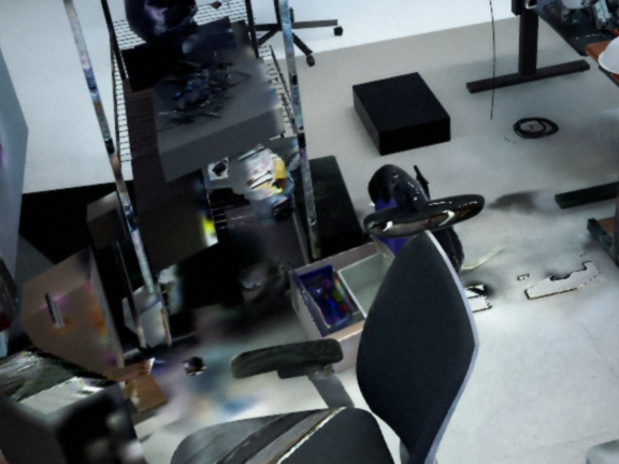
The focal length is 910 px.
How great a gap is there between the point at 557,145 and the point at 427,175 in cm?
59.3

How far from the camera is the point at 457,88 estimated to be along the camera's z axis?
14.576ft

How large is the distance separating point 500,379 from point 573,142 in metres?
1.46

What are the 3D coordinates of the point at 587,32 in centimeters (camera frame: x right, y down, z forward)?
(97.3, -69.8, 318.6)

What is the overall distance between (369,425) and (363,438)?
0.04 m

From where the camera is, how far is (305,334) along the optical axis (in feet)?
10.42

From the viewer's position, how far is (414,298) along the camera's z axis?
1.85 m

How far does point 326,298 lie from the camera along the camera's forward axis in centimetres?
310.8

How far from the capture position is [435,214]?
3.11 meters

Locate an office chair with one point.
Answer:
(412, 342)

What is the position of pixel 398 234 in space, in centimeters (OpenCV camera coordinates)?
(30.3, 0.9, 309.5)

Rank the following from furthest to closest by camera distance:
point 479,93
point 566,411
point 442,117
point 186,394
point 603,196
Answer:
point 479,93, point 442,117, point 603,196, point 186,394, point 566,411

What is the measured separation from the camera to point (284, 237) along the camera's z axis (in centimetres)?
363.5

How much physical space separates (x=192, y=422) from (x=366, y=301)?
740mm

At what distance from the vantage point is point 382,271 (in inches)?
127.83

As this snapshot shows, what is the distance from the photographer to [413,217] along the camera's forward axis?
3.10m

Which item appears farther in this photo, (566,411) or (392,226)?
(392,226)

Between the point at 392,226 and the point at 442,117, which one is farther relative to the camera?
the point at 442,117
